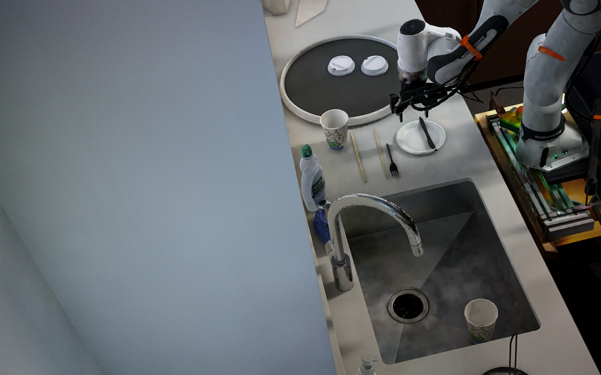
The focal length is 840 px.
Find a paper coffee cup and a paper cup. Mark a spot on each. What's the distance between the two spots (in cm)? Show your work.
Paper coffee cup: pixel (336, 133), depth ≈ 256.0 cm
Paper cup: pixel (479, 330), depth ≈ 221.9 cm
Difference across the image ≈ 65.5 cm
Depth difference = 256.0 - 221.9 = 34.1 cm
Straight-line distance = sqrt(difference across the image^2 + depth difference^2) = sqrt(65.5^2 + 34.1^2) = 73.8 cm
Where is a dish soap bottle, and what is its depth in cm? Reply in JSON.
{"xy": [310, 187], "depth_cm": 239.7}
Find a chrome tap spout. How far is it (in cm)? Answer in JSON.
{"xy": [333, 221], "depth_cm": 207.4}
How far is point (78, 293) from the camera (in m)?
1.411
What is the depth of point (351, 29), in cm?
305.7
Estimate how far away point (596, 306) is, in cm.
312.0
